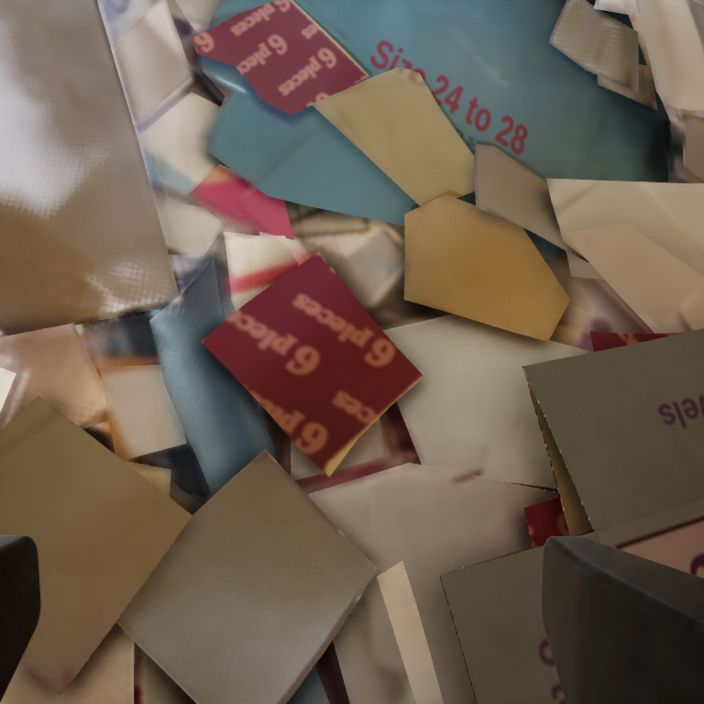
20 centimetres — is the spot at pixel (226,310) closer than that to the camera? (yes/no)
=> No.
Judge whether the spot at pixel (269,104) lies more than 60 centimetres away from the camera. (yes/no)
=> No.
Distance from the spot at pixel (517,296) to the spot at pixel (427,438)? A rough figure will do. Write numbers in words.
=> Eleven centimetres.
